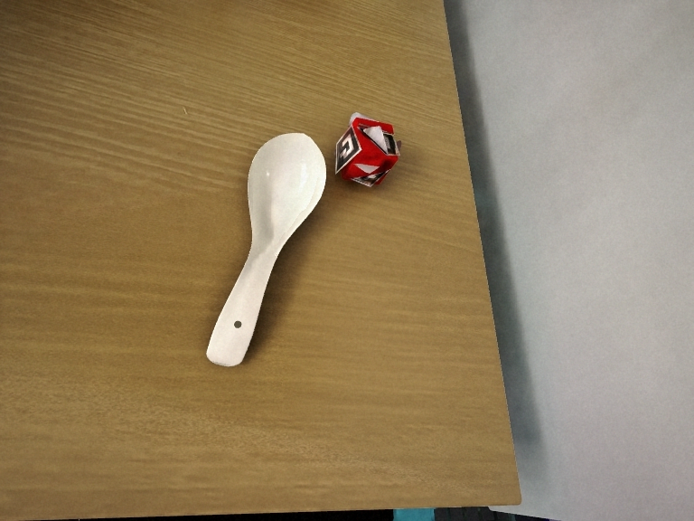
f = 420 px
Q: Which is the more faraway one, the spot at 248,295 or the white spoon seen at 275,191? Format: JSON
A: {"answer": "white spoon seen at 275,191"}
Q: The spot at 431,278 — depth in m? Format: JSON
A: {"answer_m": 0.281}
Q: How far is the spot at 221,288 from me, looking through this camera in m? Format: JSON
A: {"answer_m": 0.226}
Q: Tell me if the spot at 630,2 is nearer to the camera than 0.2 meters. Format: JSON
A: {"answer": false}
